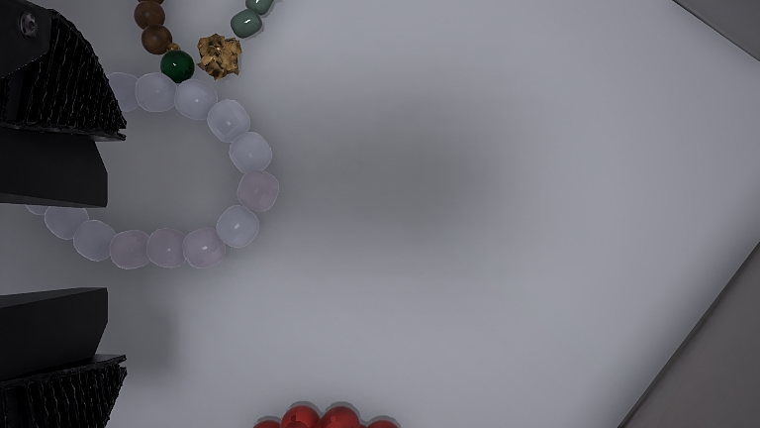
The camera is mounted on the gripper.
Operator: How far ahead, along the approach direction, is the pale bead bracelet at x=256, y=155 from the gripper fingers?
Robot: About 34 millimeters.
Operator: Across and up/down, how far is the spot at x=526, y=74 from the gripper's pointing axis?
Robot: Right 115 millimeters; up 53 millimeters.
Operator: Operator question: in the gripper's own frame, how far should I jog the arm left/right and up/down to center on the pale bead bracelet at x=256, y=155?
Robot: Right 34 millimeters; up 27 millimeters.
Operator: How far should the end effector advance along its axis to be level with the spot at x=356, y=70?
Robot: About 47 millimeters.
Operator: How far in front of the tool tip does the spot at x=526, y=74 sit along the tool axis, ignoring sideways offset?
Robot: About 49 millimeters.
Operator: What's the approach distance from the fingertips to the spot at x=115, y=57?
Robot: About 46 millimeters.
